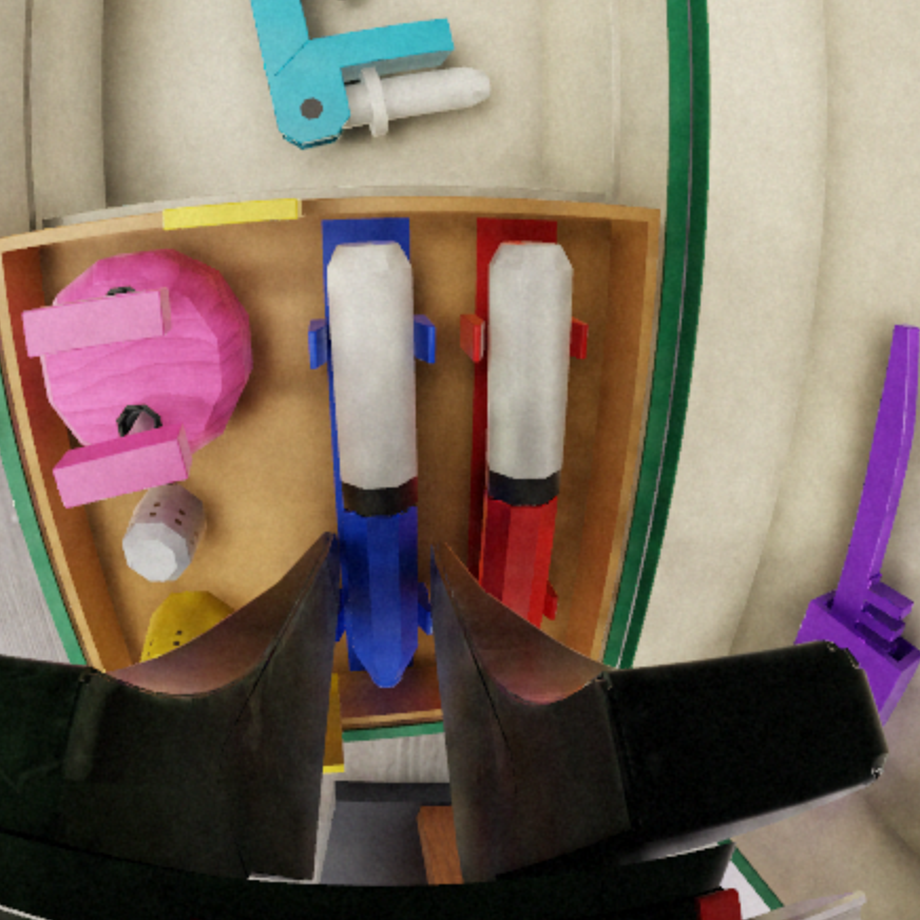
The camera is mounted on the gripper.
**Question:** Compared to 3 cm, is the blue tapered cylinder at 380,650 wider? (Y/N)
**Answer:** N.

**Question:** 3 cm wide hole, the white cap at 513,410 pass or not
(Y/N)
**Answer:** Y.

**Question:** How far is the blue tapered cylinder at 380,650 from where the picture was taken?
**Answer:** Close to 15 cm.

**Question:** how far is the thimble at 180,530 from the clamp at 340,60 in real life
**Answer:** approx 13 cm

